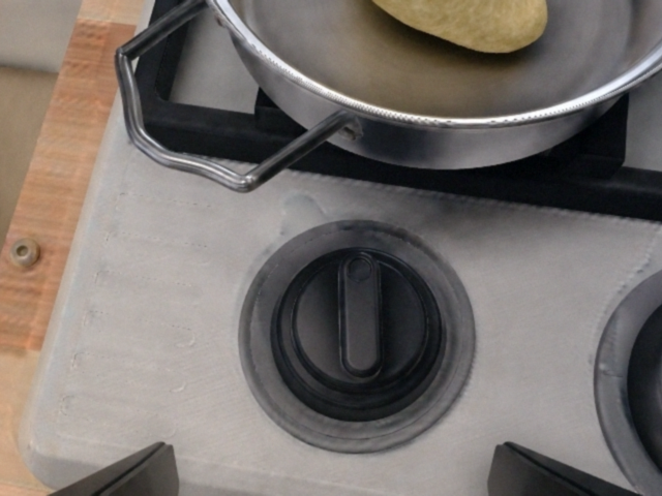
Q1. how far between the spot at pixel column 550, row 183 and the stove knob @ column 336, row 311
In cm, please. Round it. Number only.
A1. 5

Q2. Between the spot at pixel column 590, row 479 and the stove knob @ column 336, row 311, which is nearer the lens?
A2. spot at pixel column 590, row 479

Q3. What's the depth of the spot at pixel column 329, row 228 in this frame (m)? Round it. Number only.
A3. 0.16

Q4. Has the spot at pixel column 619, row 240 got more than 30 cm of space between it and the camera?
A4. no

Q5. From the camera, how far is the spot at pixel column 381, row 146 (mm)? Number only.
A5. 129

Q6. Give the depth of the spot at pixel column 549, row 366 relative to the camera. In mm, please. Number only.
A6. 150

